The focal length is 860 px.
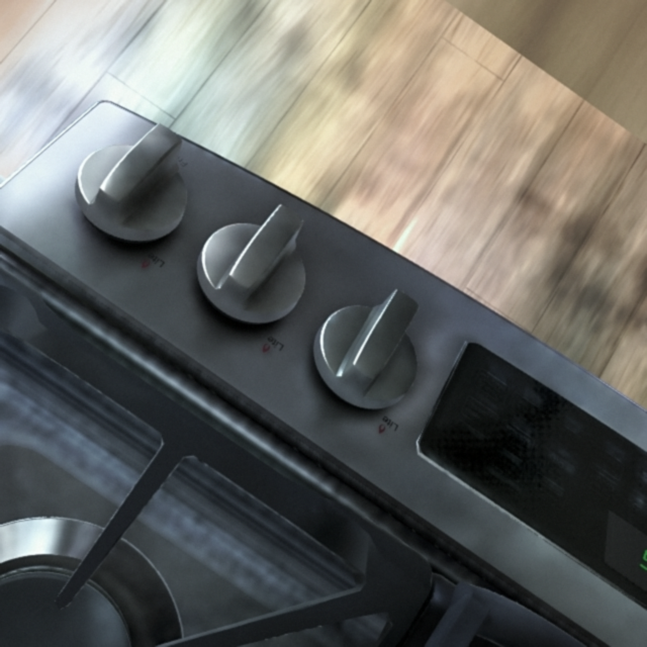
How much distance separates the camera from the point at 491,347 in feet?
1.560

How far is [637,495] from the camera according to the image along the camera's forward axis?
1.513 feet

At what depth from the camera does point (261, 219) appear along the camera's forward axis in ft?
1.504

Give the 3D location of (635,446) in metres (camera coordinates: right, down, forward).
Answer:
(0.173, 0.068, 0.479)

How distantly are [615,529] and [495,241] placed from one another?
3.464 ft

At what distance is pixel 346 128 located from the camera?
1.453 metres

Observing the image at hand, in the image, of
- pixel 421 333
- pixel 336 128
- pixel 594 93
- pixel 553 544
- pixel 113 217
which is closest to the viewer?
pixel 113 217

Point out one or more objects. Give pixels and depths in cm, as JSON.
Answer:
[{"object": "range knob", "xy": [369, 352], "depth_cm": 40.1}]

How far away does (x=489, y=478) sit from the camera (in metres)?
0.431

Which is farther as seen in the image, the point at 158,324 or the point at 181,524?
the point at 181,524

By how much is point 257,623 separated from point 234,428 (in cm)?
9.6

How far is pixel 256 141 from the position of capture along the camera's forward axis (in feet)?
4.666

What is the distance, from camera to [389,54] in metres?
1.494

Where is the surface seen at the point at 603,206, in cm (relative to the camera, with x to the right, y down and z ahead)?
(48.9, -20.4, 150.8)

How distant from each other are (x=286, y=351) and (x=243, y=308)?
3.4cm

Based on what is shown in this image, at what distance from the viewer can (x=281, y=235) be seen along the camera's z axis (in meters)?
0.409

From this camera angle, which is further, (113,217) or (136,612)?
(136,612)

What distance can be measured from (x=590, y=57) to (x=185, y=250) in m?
1.336
